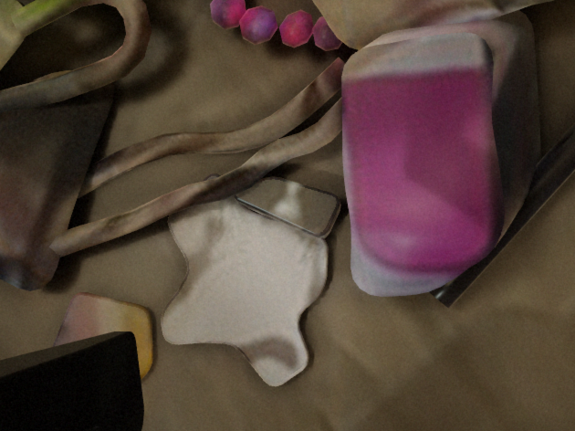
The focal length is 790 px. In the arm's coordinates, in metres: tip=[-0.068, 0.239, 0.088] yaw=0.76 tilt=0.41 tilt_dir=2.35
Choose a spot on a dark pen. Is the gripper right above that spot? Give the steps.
Dark pen: at (573, 147)
Going straight down, the gripper lands at: (388, 324)
Gap right in the image ≈ 0.045 m
Gap up in the image ≈ 0.043 m
Image right, in the arm's axes = (cos(yaw), sin(yaw)) = (cos(0.76), sin(0.76)) = (0.725, 0.689)
Image up, in the arm's axes = (-sin(yaw), cos(yaw)) = (-0.689, 0.725)
Move = gap right * image right + gap up * image up = 0.045 * (0.725, 0.689) + 0.043 * (-0.689, 0.725) = (0.003, 0.062) m
Goal = tip + move = (-0.068, 0.239) + (0.003, 0.062) = (-0.065, 0.301) m
Length of the move = sqrt(0.003^2 + 0.062^2) = 0.062 m
Lined up (within 0.02 m)? 0.062 >= 0.02, so no
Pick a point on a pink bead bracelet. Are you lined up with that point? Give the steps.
Pink bead bracelet: at (265, 25)
Going straight down, the gripper lands at: (388, 324)
Gap right in the image ≈ -0.029 m
Gap up in the image ≈ 0.073 m
Image right, in the arm's axes = (cos(yaw), sin(yaw)) = (cos(0.76), sin(0.76)) = (0.725, 0.689)
Image up, in the arm's axes = (-sin(yaw), cos(yaw)) = (-0.689, 0.725)
Move = gap right * image right + gap up * image up = -0.029 * (0.725, 0.689) + 0.073 * (-0.689, 0.725) = (-0.071, 0.033) m
Goal = tip + move = (-0.068, 0.239) + (-0.071, 0.033) = (-0.139, 0.272) m
Length of the move = sqrt((-0.071)^2 + 0.033^2) = 0.078 m
Lined up (within 0.02 m)? 0.078 >= 0.02, so no
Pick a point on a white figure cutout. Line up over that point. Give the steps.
White figure cutout: at (224, 288)
Going straight down, the gripper lands at: (388, 324)
Gap right in the image ≈ -0.041 m
Gap up in the image ≈ 0.010 m
Image right, in the arm's axes = (cos(yaw), sin(yaw)) = (cos(0.76), sin(0.76)) = (0.725, 0.689)
Image up, in the arm's axes = (-sin(yaw), cos(yaw)) = (-0.689, 0.725)
Move = gap right * image right + gap up * image up = -0.041 * (0.725, 0.689) + 0.010 * (-0.689, 0.725) = (-0.037, -0.021) m
Goal = tip + move = (-0.068, 0.239) + (-0.037, -0.021) = (-0.105, 0.218) m
Length of the move = sqrt((-0.037)^2 + (-0.021)^2) = 0.043 m
Lined up to begin with (within 0.02 m)? 0.043 >= 0.02, so no
